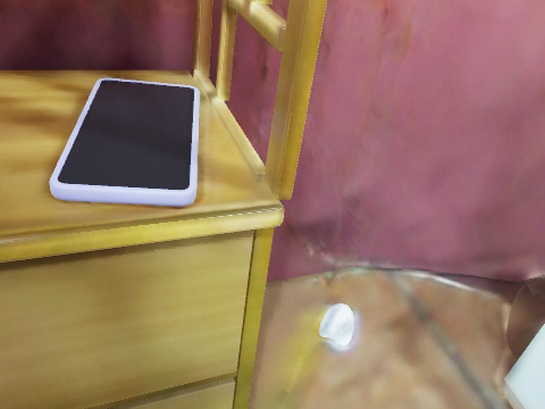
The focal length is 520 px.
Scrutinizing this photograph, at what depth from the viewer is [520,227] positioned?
855mm

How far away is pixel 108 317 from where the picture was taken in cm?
34.6

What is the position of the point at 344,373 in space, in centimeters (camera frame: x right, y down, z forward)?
(9.7, 22.6, 69.9)

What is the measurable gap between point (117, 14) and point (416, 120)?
0.392 metres

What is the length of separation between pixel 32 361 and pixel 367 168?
0.508 metres

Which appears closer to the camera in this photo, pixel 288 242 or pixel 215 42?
pixel 215 42

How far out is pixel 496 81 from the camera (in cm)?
67.8

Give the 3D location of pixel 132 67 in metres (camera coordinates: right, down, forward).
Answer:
(-0.145, -0.142, 0.549)

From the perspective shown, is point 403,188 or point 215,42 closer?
point 215,42

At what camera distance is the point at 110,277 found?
329 mm

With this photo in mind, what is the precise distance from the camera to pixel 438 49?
638 mm

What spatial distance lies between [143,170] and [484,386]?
1.947ft

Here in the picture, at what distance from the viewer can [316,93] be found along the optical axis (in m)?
0.633

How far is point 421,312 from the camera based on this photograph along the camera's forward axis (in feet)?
2.679

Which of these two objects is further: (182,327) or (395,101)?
(395,101)

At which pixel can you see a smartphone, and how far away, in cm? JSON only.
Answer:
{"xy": [150, 135], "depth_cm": 37.4}

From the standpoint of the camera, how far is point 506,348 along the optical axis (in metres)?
0.776

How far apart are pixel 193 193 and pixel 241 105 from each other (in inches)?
12.40
